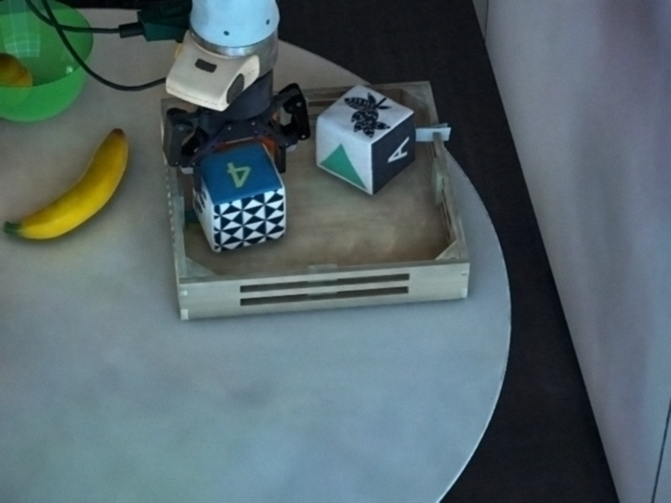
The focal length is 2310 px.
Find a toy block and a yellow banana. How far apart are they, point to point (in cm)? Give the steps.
Toy block: pixel (232, 193), depth ≈ 239.8 cm
Yellow banana: pixel (67, 211), depth ≈ 244.3 cm
Offset in the image plane ≈ 17.8 cm
Depth offset = 244.3 − 239.8 = 4.5 cm
Straight-line distance = √(offset in the image plane² + depth offset²) = √(17.8² + 4.5²) = 18.4 cm
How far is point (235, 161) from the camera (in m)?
2.429
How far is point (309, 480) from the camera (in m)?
2.245
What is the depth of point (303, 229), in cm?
247.3
